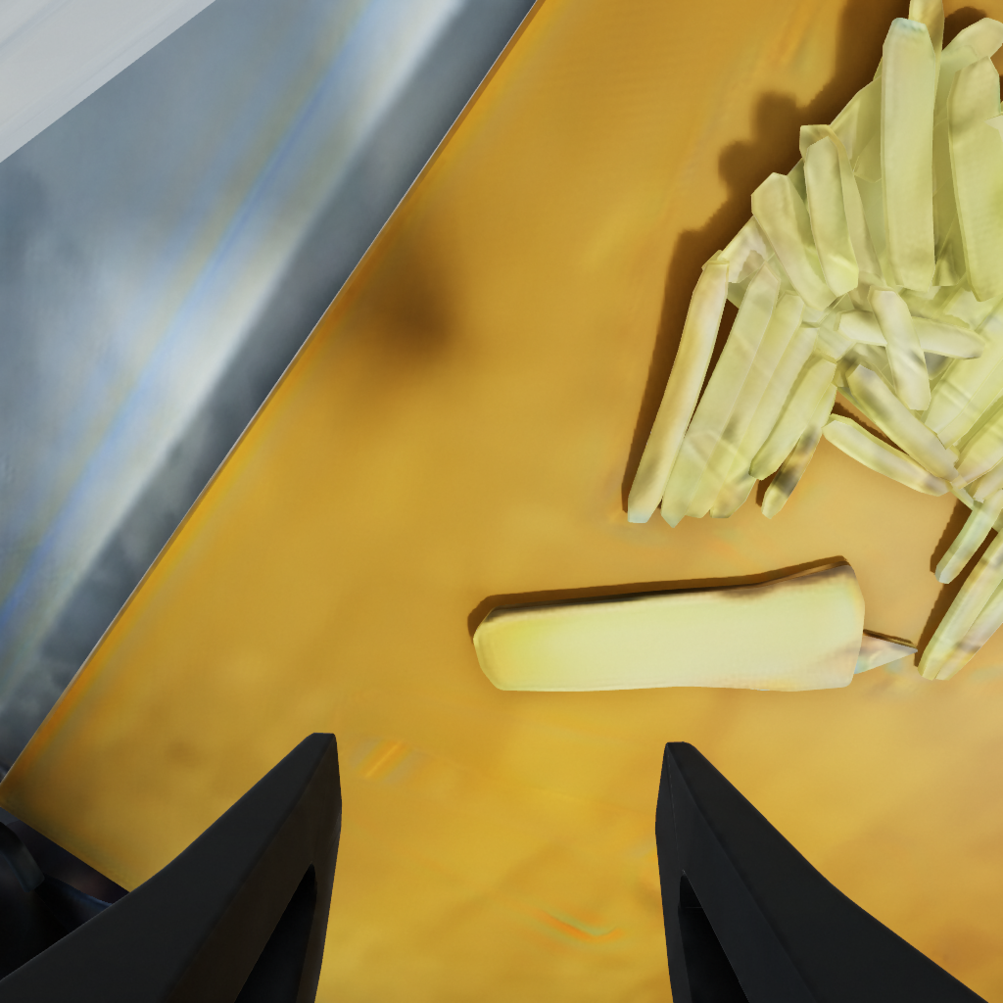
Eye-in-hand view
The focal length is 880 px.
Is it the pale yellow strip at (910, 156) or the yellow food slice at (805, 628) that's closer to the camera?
pale yellow strip

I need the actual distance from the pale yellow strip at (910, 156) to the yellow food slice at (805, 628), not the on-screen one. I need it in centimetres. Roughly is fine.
9

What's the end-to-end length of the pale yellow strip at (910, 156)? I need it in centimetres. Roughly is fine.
4

